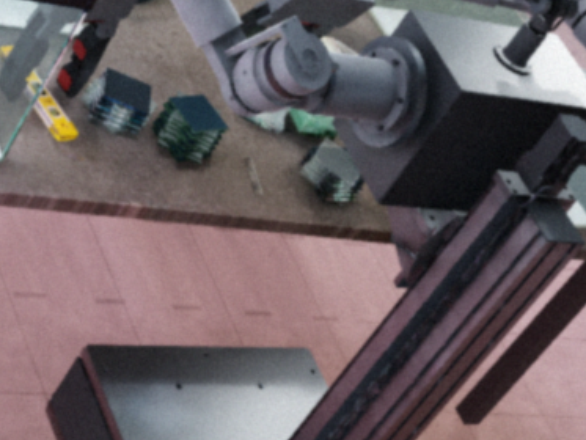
Compute the depth of the yellow spirit level seen at 44,106 in camera coordinates. Answer in a sentence.
That's 9.3 feet.

I need to know: is pixel 453,79 over 3 feet from the camera?
Yes

What depth would a depth sensor at the camera report for pixel 481,242? Answer in a sentence.
The depth is 8.2 feet.

